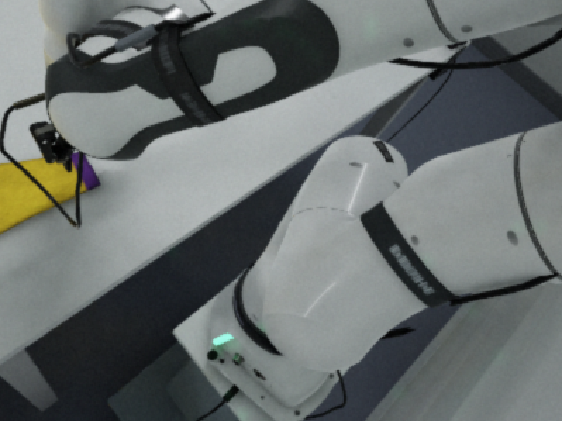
Can you measure the spot at pixel (171, 361) to the spot at pixel (50, 159)? Answer in centimetres. Digits only.
=> 87.6
Can you tell how far the spot at pixel (171, 361) is from the camera? Answer in centimetres. Digits only.
=> 131.5
Looking at this photo, would you say the spot at pixel (279, 182) is nearer to the camera than the spot at pixel (48, 145)? Reply YES or NO.
=> NO.
depth from camera for the spot at pixel (124, 307)
Answer in centimetres. Digits only.
=> 134.6
How much farther from the viewer is the spot at pixel (50, 159) than the spot at pixel (307, 359)? Answer in centimetres. Digits only.
=> 15.8
Compute the depth of the spot at pixel (289, 244) in camera coordinates. Answer in centimetres. Digits only.
=> 45.5
Please compute the straight-line distance between the spot at pixel (48, 145) and the spot at pixel (279, 182). Answer in centimetres. Digits only.
=> 118.9
